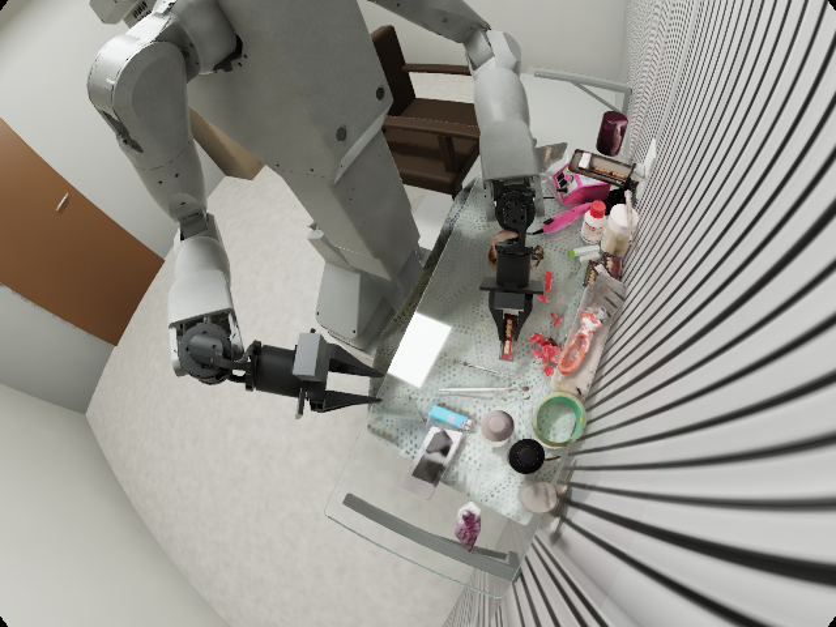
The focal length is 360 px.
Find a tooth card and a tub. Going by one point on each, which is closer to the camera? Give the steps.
Tooth card: pixel (508, 336), depth ≈ 60.4 cm
Tub: pixel (527, 494), depth ≈ 45.7 cm
Compare the depths: 45.7 < 60.4
Closer to the camera: tub
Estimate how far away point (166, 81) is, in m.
0.302
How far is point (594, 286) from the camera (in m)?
0.570
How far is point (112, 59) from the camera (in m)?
0.231
